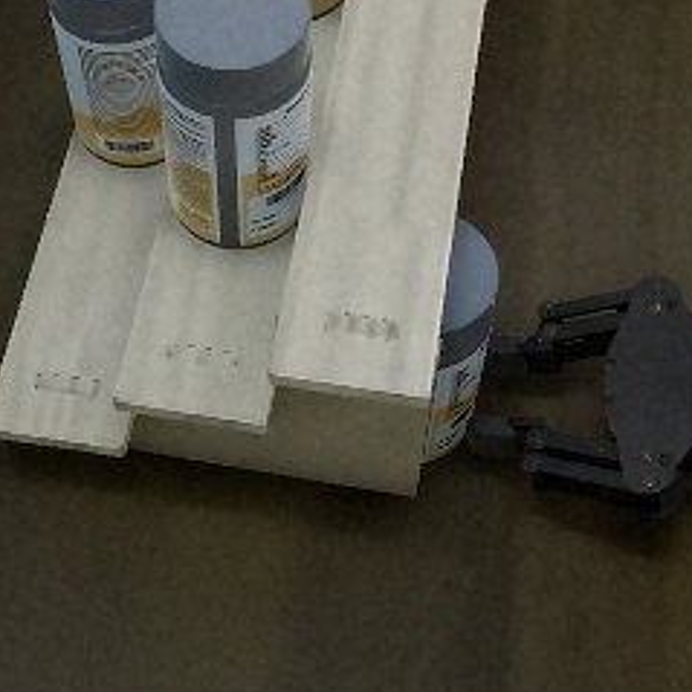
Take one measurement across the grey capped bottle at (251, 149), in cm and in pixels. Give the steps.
Physical size: about 5.1 cm
Edge pixels: (165, 154), (309, 146)
Size in the image = sqrt((309 - 165)^2 + (154 - 146)^2) = 144 px
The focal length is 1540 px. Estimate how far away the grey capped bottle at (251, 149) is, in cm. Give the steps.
Depth = focal length * physical size / size in the image = 1540 * 5.1 / 144 = 54.5 cm
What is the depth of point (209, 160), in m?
0.527
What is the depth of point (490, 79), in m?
0.726
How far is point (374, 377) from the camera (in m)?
0.498
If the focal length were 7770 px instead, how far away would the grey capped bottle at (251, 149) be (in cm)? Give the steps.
Depth = focal length * physical size / size in the image = 7770 * 5.1 / 144 = 275.2 cm
